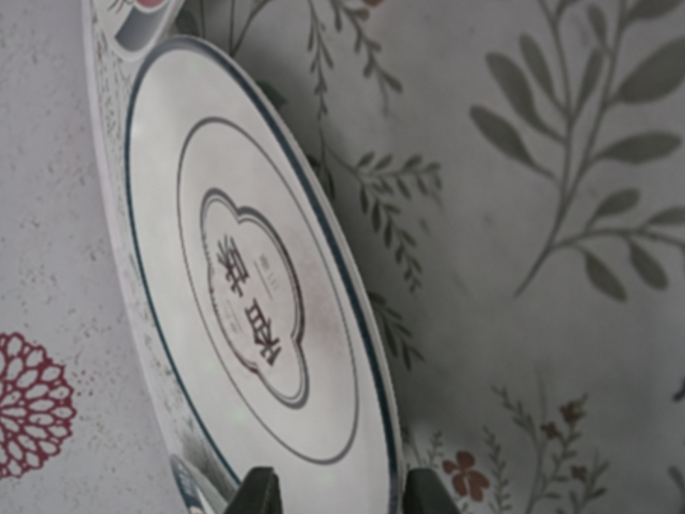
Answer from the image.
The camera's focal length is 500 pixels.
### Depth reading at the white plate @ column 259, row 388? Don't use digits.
one hundred seventy-seven millimetres

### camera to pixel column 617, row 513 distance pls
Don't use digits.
seventy-four millimetres

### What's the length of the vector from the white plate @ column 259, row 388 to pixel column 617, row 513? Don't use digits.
one hundred thirty millimetres

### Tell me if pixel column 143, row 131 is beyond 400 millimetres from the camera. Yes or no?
no

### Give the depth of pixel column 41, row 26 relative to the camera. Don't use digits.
three hundred eight millimetres

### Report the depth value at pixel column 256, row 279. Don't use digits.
one hundred fifty millimetres

